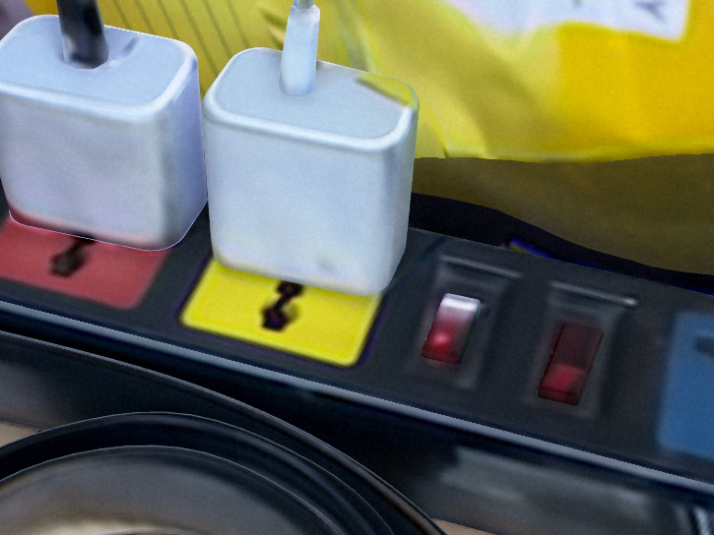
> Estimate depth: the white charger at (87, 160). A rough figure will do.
I'd estimate 11 inches.
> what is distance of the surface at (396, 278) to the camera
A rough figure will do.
Its depth is about 11 inches.
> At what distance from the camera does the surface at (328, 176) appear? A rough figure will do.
I'd estimate 10 inches.
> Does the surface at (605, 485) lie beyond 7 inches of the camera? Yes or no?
Yes.
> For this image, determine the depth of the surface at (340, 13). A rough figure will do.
Its depth is about 10 inches.
